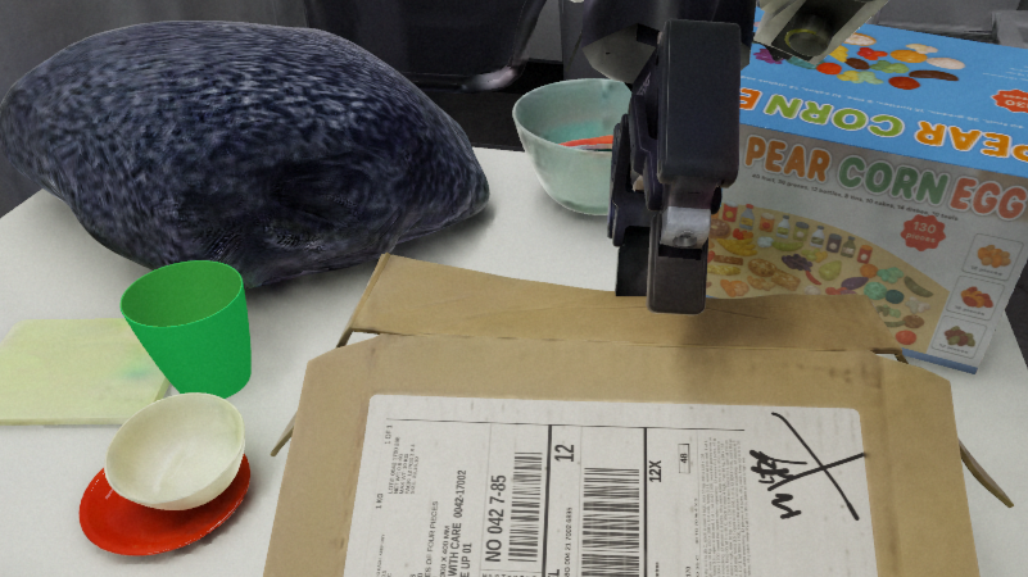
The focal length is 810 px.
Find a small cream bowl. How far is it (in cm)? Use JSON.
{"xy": [207, 451], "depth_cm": 52.5}
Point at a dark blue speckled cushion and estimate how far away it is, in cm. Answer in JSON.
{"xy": [236, 142], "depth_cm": 56.5}
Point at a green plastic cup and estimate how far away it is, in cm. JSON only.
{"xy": [203, 307], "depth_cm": 58.9}
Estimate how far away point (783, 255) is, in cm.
62.2
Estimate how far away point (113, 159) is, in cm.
56.7
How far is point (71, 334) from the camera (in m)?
0.615
